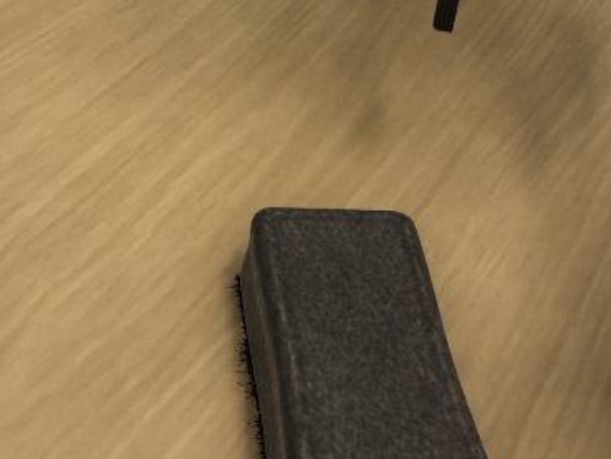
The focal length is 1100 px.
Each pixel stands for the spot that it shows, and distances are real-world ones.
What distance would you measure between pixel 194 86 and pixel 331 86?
55 mm

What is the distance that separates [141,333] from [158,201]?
0.204 feet

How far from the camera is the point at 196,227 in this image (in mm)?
360

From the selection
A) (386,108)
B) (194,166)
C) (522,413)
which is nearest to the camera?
(522,413)

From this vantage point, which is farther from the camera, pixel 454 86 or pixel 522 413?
pixel 454 86

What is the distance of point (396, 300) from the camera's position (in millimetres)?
305

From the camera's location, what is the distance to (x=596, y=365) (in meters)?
0.339

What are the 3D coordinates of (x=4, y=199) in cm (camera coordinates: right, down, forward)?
(-10.0, -1.0, 35.6)

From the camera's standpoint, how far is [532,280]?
1.195 feet

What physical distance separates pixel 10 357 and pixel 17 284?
30 millimetres

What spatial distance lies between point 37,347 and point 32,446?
0.036m

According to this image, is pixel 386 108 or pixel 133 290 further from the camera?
pixel 386 108

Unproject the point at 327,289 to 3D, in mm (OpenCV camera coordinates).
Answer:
(6, 16, 304)

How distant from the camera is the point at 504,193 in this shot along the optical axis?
39.9 centimetres

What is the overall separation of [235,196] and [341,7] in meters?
0.147

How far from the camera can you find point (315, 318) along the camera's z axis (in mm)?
295

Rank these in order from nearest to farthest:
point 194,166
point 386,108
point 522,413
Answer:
point 522,413 → point 194,166 → point 386,108

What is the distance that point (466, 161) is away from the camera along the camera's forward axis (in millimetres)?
410

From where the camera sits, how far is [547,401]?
1.064 feet

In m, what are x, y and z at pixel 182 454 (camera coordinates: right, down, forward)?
(-0.032, 0.060, 0.289)

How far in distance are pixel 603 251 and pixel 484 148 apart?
0.205 ft

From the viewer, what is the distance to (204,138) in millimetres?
398
